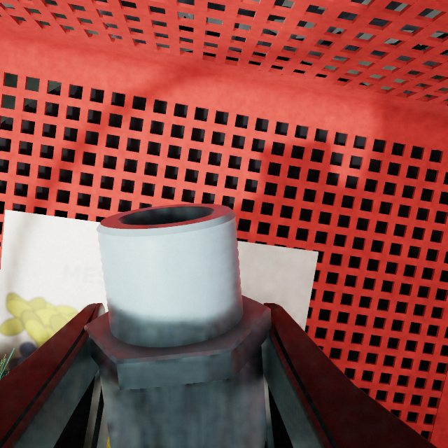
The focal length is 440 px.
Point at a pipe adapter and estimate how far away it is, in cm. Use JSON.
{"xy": [185, 368], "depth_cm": 6.9}
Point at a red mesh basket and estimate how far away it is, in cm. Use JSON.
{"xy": [54, 264], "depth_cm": 17.4}
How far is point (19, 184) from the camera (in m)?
0.18
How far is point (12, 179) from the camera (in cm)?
16.9
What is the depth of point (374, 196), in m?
0.18
